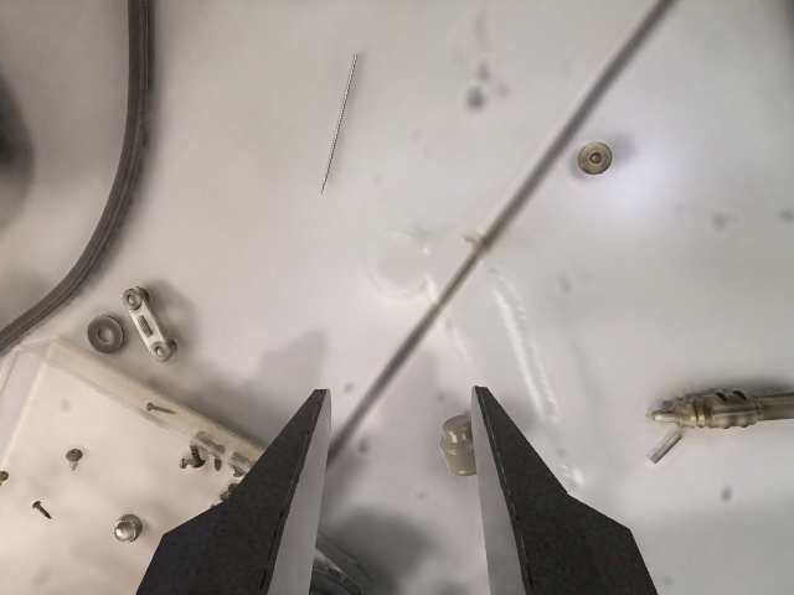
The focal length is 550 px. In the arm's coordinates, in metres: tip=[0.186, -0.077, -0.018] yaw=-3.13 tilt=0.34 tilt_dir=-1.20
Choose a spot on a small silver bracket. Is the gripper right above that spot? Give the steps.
Small silver bracket: pixel (139, 315)
Going straight down, the gripper lands at: (432, 321)
Error right in the image: about -0.083 m
Error up in the image: about 0.001 m
Image right, in the arm's axes = (cos(yaw), sin(yaw)) = (cos(-3.13), sin(-3.13)) = (-1.000, -0.012)
Image up, in the arm's axes = (-sin(yaw), cos(yaw)) = (0.012, -1.000)
Move = error right * image right + error up * image up = -0.083 * (-1.000, -0.012) + 0.001 * (0.012, -1.000) = (0.083, 0.000) m
New position = tip + move = (0.186, -0.077) + (0.083, 0.000) = (0.269, -0.077) m
Distance to move = sqrt(0.083^2 + 0.000^2) = 0.083 m
Lined up (within 0.02 m)? 0.083 >= 0.02, so no
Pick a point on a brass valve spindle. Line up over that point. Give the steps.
Brass valve spindle: pixel (704, 415)
Going straight down, the gripper lands at: (432, 321)
Error right in the image: about 0.068 m
Error up in the image: about -0.021 m
Image right, in the arm's axes = (cos(yaw), sin(yaw)) = (cos(-3.13), sin(-3.13)) = (-1.000, -0.012)
Image up, in the arm's axes = (-sin(yaw), cos(yaw)) = (0.012, -1.000)
Move = error right * image right + error up * image up = 0.068 * (-1.000, -0.012) + (-0.021) * (0.012, -1.000) = (-0.068, 0.020) m
New position = tip + move = (0.186, -0.077) + (-0.068, 0.020) = (0.118, -0.057) m
Distance to move = sqrt((-0.068)^2 + 0.020^2) = 0.071 m
Already lined up (within 0.02 m)? 0.071 >= 0.02, so no
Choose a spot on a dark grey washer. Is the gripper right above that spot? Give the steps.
Dark grey washer: pixel (107, 348)
Going straight down, the gripper lands at: (432, 321)
Error right in the image: about -0.096 m
Error up in the image: about -0.010 m
Image right, in the arm's axes = (cos(yaw), sin(yaw)) = (cos(-3.13), sin(-3.13)) = (-1.000, -0.012)
Image up, in the arm's axes = (-sin(yaw), cos(yaw)) = (0.012, -1.000)
Move = error right * image right + error up * image up = -0.096 * (-1.000, -0.012) + (-0.010) * (0.012, -1.000) = (0.096, 0.011) m
New position = tip + move = (0.186, -0.077) + (0.096, 0.011) = (0.282, -0.066) m
Distance to move = sqrt(0.096^2 + 0.011^2) = 0.097 m
Lined up (within 0.02 m)? 0.097 >= 0.02, so no
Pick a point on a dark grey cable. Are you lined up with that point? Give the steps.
Dark grey cable: pixel (125, 186)
Going straight down, the gripper lands at: (432, 321)
Error right in the image: about -0.084 m
Error up in the image: about 0.036 m
Image right, in the arm's axes = (cos(yaw), sin(yaw)) = (cos(-3.13), sin(-3.13)) = (-1.000, -0.012)
Image up, in the arm's axes = (-sin(yaw), cos(yaw)) = (0.012, -1.000)
Move = error right * image right + error up * image up = -0.084 * (-1.000, -0.012) + 0.036 * (0.012, -1.000) = (0.084, -0.035) m
New position = tip + move = (0.186, -0.077) + (0.084, -0.035) = (0.270, -0.112) m
Distance to move = sqrt(0.084^2 + (-0.035)^2) = 0.091 m
Lined up (within 0.02 m)? 0.091 >= 0.02, so no
